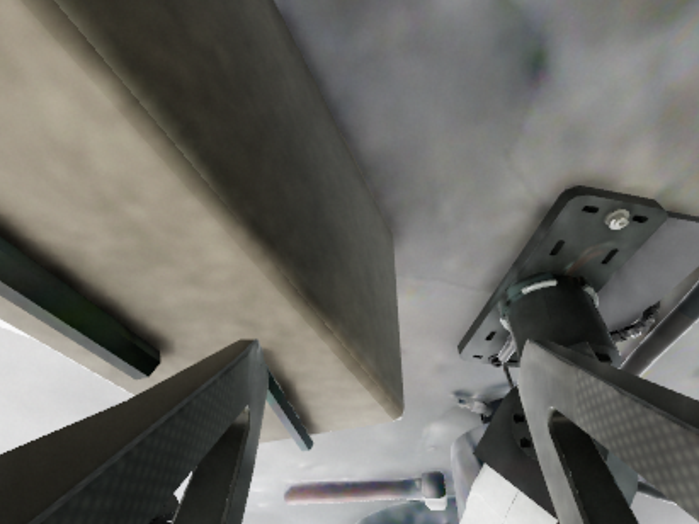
Query: Guess how far the thin hexagonal rod at <291, 426> is from the lens. Measure in mm.
Result: 186 millimetres
Query: I'd like the distance from the camera to the brown handled hammer at <432, 492>. Measure in mm.
Result: 628 millimetres
Query: Measure the straight-line distance from the point at <97, 307> to the point at <233, 383>. Measure in mm.
Result: 94 millimetres
Query: From where this photo was taken, how far away is the black hose at <686, 317>? Measure in mm.
Result: 317 millimetres
Query: Say how far the thin hexagonal rod at <291, 426> is from the point at <596, 194>. Measure in mm.
Result: 217 millimetres
Query: What is the distance between the brown handled hammer at <432, 492> and the point at <101, 514>, measured point to point? Measure in mm.
Result: 692 millimetres
